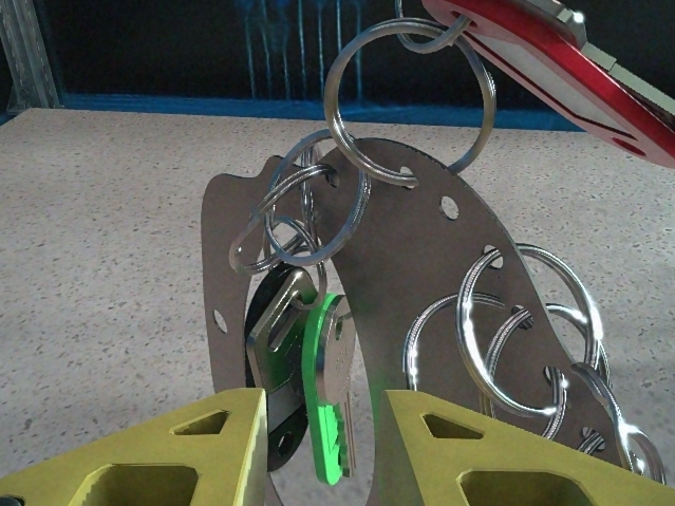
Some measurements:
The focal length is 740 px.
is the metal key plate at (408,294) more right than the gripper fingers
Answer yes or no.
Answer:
yes
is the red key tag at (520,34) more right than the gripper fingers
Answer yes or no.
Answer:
yes
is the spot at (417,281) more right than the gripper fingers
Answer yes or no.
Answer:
yes
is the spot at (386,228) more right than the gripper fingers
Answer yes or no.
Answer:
yes
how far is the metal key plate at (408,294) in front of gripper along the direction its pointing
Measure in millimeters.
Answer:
approx. 33 mm
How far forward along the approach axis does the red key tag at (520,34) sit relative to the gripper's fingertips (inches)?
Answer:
approx. 0.7 in
